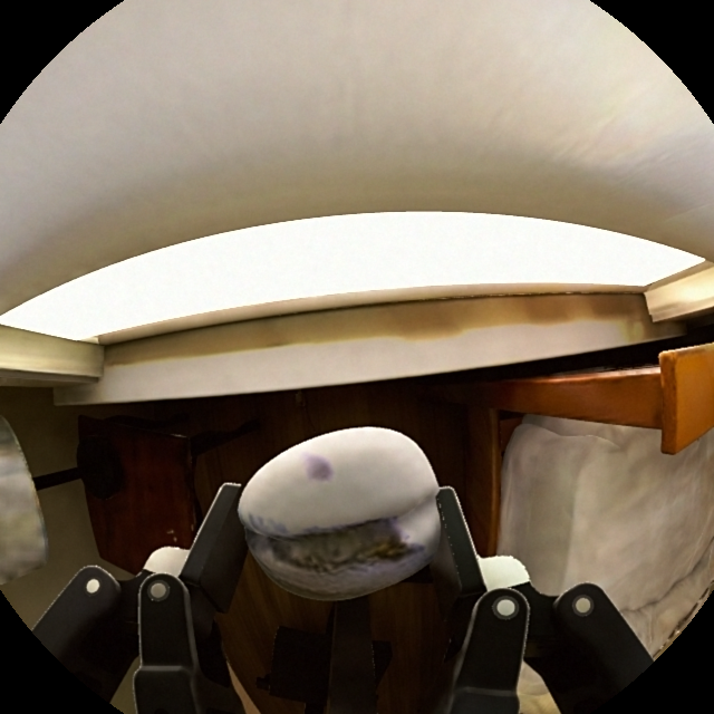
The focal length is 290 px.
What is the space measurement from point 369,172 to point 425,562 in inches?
4.11

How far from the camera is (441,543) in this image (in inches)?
2.56

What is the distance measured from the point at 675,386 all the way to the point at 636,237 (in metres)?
0.093

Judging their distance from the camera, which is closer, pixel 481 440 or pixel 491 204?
pixel 491 204

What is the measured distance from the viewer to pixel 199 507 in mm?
542

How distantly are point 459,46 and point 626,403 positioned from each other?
24.6 centimetres

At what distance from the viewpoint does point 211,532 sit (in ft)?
0.198

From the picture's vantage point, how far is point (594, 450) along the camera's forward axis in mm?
257

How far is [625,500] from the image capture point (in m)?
0.219

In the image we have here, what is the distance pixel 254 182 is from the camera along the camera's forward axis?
0.060m

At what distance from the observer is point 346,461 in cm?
6.8

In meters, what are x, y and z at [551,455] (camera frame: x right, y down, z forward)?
(0.267, 0.135, 0.325)

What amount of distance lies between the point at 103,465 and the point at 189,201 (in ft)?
2.274

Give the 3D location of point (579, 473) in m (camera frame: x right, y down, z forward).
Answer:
(0.268, 0.140, 0.263)

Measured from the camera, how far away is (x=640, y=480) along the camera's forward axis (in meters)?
0.216

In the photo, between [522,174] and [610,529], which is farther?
[610,529]

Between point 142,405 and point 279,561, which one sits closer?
point 279,561
